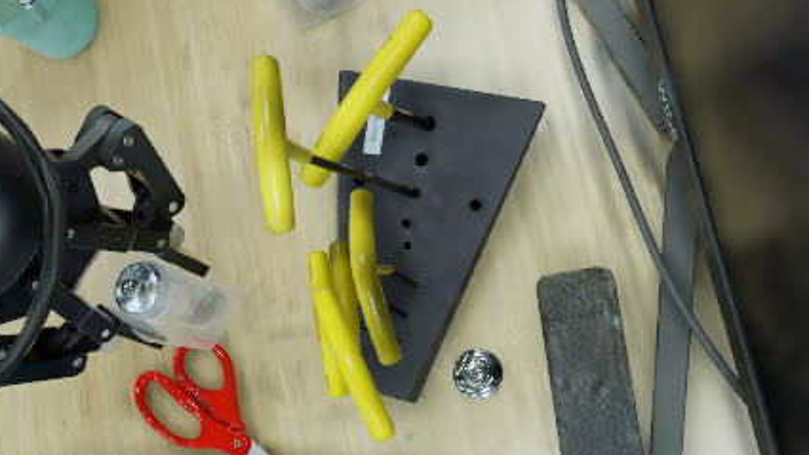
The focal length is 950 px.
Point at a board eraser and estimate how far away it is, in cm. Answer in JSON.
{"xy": [608, 414], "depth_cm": 53.8}
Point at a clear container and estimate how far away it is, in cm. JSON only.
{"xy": [208, 322], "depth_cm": 51.7}
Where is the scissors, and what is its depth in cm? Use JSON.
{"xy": [231, 440], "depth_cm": 62.7}
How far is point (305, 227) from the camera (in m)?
0.642
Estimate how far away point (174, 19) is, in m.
0.695
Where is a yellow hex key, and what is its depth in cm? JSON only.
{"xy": [372, 415], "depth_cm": 45.2}
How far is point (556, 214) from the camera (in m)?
0.591
